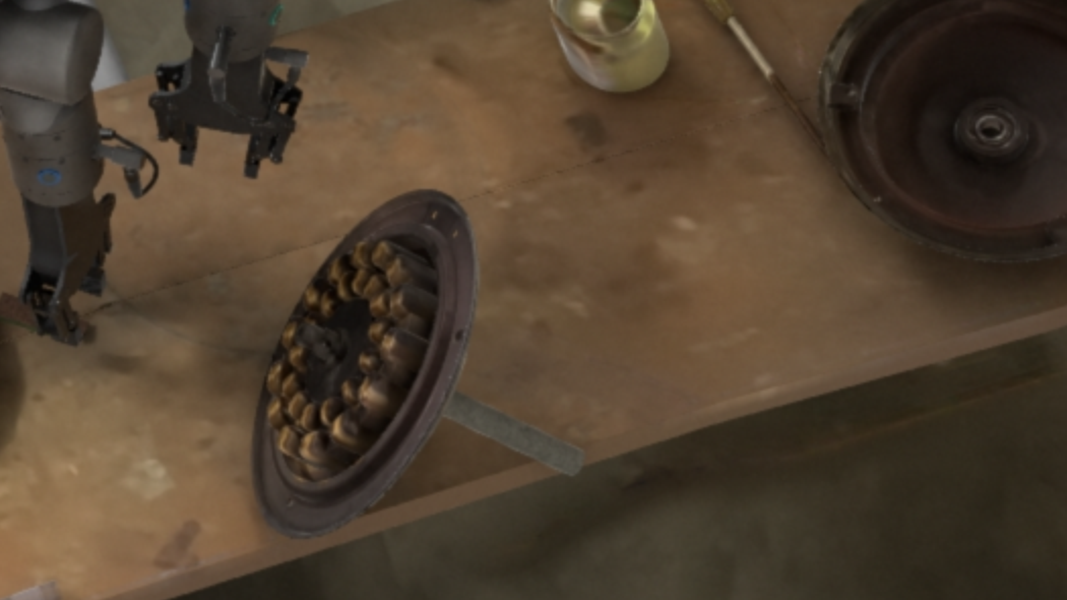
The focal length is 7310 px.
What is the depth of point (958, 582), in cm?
503.3
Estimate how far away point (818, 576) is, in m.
5.03
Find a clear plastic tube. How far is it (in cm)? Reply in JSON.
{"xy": [51, 596], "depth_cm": 440.5}
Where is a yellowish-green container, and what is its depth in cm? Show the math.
Pixel: (612, 1)
Edge pixels: (561, 43), (654, 6)
Size in the image = √((654 - 561)² + (43 - 6)²) = 100 px
Physical size ≈ 6.4 cm
Distance = focal length × physical size / size in the image = 7310 × 6.4 / 100 = 467.8 cm
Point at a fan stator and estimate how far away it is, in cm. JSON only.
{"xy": [407, 324], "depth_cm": 433.5}
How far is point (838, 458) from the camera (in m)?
5.08
